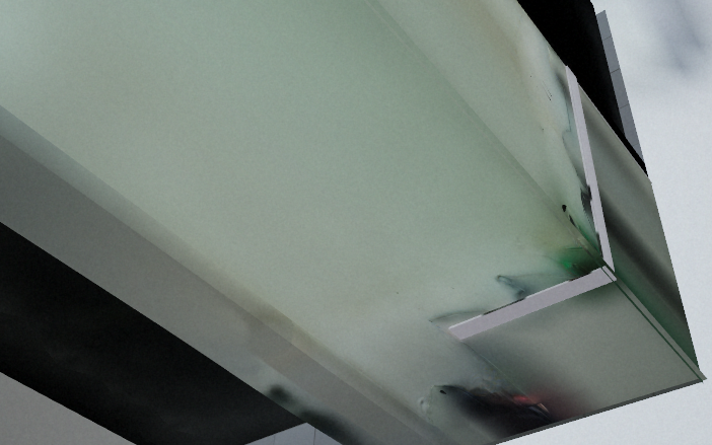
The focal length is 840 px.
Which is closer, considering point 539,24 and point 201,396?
point 539,24

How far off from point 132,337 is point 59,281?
47.8 cm

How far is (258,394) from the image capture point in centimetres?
435.8

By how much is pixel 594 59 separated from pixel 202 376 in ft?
8.520

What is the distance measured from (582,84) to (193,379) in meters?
2.369

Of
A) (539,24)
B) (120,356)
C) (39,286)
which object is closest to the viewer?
(539,24)

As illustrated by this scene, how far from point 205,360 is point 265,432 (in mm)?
732

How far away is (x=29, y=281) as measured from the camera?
3750 mm

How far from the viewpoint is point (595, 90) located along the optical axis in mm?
4099

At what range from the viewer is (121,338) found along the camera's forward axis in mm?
4043

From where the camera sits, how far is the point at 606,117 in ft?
12.334

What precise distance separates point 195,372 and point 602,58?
2.729m

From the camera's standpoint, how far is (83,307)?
3876 millimetres

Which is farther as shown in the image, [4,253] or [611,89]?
[611,89]

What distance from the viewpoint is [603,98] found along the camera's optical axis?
4175 mm

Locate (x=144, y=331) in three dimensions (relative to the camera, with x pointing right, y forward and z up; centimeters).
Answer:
(-100.0, 399.4, -51.8)

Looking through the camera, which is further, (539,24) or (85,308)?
(85,308)

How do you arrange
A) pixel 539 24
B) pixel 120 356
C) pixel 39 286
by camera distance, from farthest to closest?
pixel 120 356 > pixel 39 286 > pixel 539 24

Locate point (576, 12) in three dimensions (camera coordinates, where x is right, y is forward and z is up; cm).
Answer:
(118.0, 450.4, 112.3)

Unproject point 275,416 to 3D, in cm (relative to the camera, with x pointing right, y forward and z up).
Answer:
(-43.0, 451.0, -103.3)

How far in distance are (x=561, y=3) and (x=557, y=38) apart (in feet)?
1.588

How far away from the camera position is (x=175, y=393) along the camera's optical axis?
173.08 inches

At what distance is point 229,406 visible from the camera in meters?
4.465
